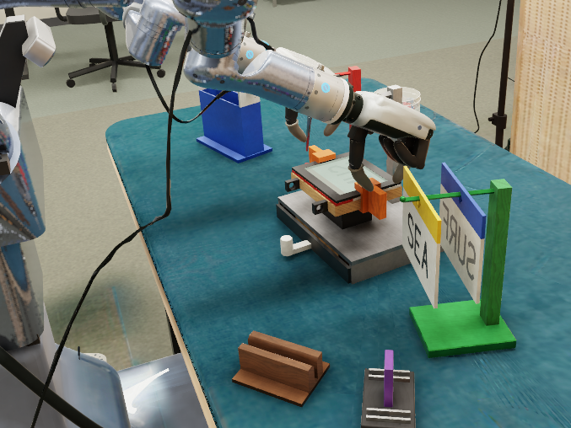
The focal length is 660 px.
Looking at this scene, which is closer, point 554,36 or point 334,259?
point 334,259

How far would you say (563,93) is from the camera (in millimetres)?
1945

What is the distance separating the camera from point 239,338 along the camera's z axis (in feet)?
2.741

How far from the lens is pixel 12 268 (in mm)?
791

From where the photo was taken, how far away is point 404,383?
72.1 centimetres

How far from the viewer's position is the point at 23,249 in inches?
32.16

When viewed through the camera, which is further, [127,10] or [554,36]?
[554,36]

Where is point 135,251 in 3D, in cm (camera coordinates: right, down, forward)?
(-55.4, 13.7, 246.5)

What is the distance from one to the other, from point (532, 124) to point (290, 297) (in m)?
1.528

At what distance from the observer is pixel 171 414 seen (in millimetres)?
1291

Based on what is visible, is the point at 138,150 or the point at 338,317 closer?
the point at 338,317

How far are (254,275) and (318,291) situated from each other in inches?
4.01

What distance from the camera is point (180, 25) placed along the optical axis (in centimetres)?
85.1

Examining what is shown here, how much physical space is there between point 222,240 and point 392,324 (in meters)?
0.326

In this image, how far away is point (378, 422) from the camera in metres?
0.676

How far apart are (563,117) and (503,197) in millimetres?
1408

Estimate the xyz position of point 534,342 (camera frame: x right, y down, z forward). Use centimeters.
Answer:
(29.5, 15.2, 79.5)
